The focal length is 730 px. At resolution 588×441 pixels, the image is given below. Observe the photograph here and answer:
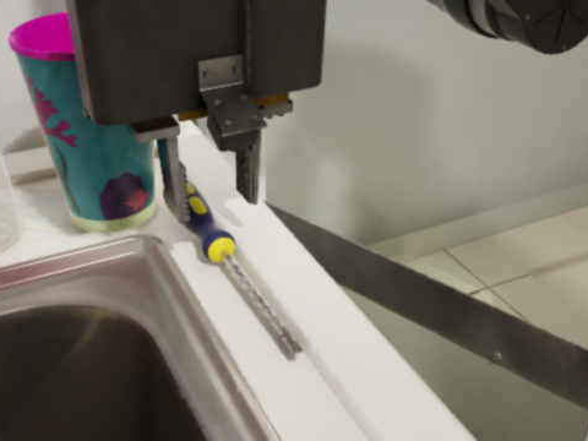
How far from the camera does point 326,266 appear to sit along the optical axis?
23.18 inches

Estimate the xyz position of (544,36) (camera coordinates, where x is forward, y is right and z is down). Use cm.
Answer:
(54.4, 18.3, -13.5)

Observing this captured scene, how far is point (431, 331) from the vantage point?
21.29 inches

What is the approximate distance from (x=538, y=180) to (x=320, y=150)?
2.588 ft

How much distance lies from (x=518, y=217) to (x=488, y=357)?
180.3 cm

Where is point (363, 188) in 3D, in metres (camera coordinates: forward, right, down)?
(1.882, 0.176, -0.083)

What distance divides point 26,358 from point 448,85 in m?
1.545

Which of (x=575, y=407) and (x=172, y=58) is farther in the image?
(x=575, y=407)

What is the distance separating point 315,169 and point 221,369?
54.78 inches

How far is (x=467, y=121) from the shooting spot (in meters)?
1.940

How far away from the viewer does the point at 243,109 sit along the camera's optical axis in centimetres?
41.0

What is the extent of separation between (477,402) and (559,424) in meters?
0.061

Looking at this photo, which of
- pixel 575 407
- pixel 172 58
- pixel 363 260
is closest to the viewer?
pixel 172 58

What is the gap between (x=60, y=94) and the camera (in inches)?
17.74

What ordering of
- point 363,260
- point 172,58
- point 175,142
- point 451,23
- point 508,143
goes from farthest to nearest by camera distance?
point 508,143 → point 451,23 → point 363,260 → point 175,142 → point 172,58

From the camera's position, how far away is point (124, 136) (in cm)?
47.9

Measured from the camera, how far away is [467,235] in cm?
216.3

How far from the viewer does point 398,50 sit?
172.5 cm

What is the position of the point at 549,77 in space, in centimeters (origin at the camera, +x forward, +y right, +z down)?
(200.3, 68.6, -38.4)

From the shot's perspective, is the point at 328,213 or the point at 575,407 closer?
the point at 575,407

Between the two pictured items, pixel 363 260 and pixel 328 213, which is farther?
pixel 328 213

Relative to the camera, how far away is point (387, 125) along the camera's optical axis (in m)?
1.819

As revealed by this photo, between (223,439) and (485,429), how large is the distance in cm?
25.2
